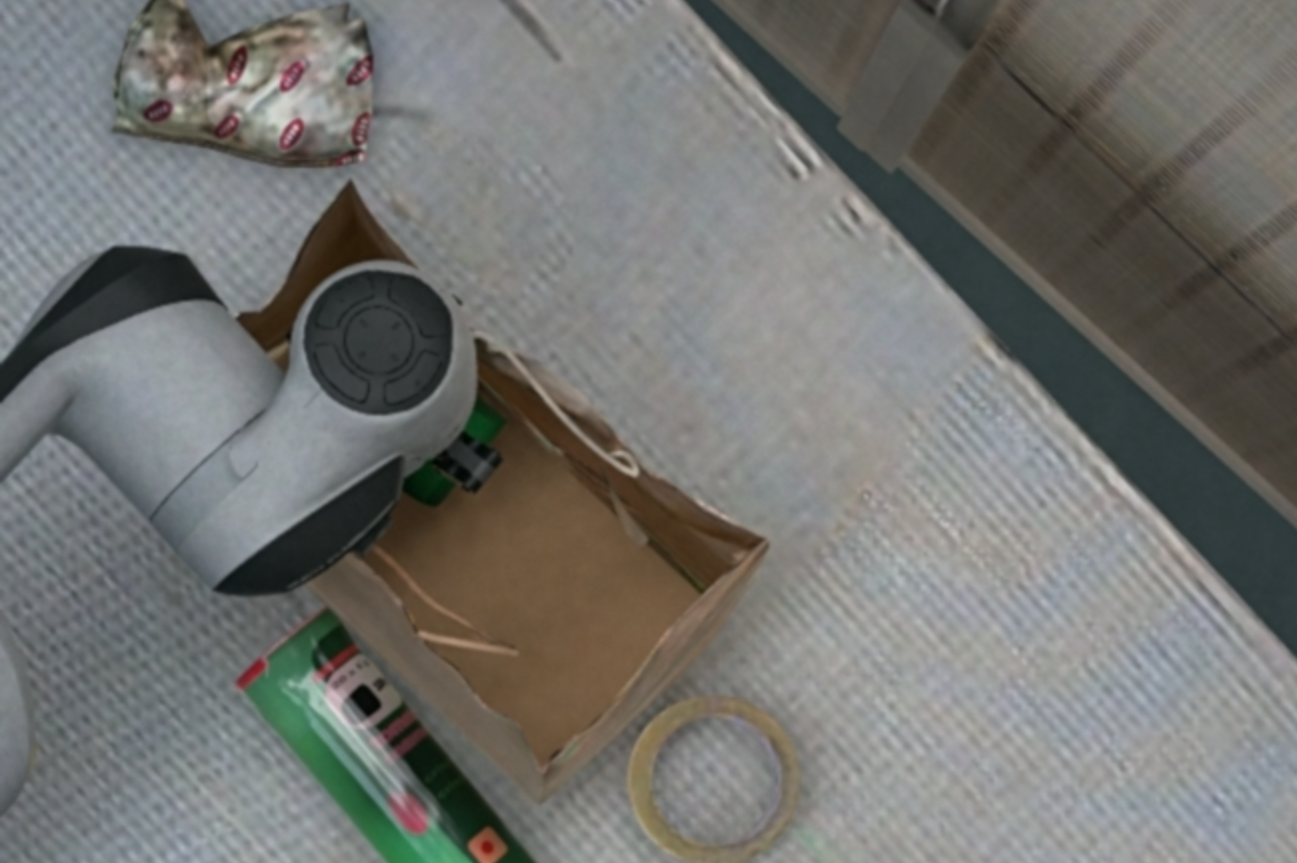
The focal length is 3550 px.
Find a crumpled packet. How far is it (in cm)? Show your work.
Position in the image: (248, 106)
Edges: (116, 72), (371, 88)
Size in pixels = √((371 - 116)² + (88 - 72)²) = 256 px
Physical size ≈ 15.0 cm
Distance = focal length × physical size / size in pixels = 3550 × 15.0 / 256 = 208.0 cm
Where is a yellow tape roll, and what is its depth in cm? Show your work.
Position in the image: (766, 738)
Edges: (627, 780), (798, 780)
Size in pixels = 798 - 627 = 171 px
Physical size ≈ 10.1 cm
Distance = focal length × physical size / size in pixels = 3550 × 10.1 / 171 = 209.7 cm
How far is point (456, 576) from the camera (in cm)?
212.0
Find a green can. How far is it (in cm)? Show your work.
Position in the image: (332, 732)
Edges: (349, 818), (439, 744)
Size in pixels = √((439 - 349)² + (818 - 744)²) = 117 px
Physical size ≈ 6.8 cm
Distance = focal length × physical size / size in pixels = 3550 × 6.8 / 117 = 206.3 cm
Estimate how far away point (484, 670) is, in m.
2.12
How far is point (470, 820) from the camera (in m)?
2.06
